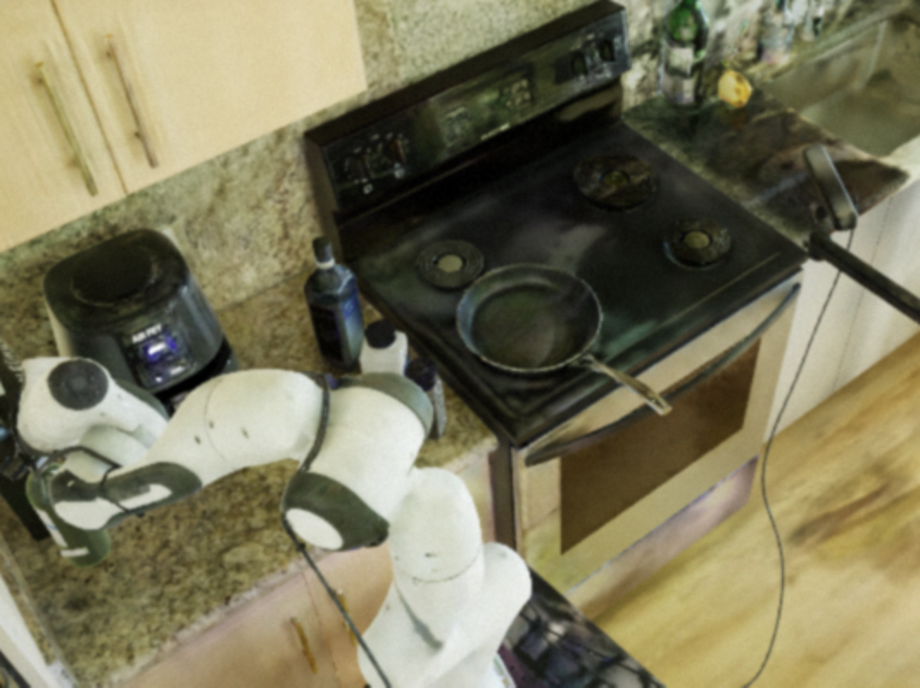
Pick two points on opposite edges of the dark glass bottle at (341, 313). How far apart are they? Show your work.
True span ≈ 9.6 cm
Edges: (311, 321), (361, 308)
Span in the image = √((361 − 311)² + (321 − 308)²) = 52 px
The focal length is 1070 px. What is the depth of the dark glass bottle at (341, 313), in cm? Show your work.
Distance from the camera = focal length × true span ÷ span in the image = 1070 × 9.6 ÷ 52 = 197.5 cm
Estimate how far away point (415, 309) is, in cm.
212.7
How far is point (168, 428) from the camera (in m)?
1.24
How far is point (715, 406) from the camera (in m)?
2.35
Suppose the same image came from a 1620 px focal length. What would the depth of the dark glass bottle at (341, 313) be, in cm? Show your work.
Distance from the camera = focal length × true span ÷ span in the image = 1620 × 9.6 ÷ 52 = 299.1 cm
